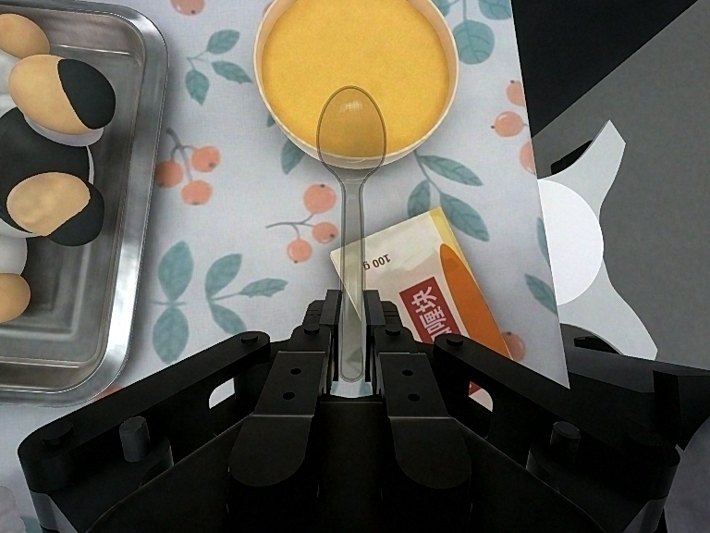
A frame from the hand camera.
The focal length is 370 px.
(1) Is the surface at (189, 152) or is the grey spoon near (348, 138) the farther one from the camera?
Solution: The surface at (189, 152) is farther.
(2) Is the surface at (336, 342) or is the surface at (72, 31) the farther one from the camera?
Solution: The surface at (72, 31) is farther.
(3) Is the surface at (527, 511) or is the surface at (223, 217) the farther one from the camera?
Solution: The surface at (223, 217) is farther.
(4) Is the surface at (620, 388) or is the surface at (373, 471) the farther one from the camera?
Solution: The surface at (620, 388) is farther.
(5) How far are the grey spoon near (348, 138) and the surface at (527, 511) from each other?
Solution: approx 15.4cm
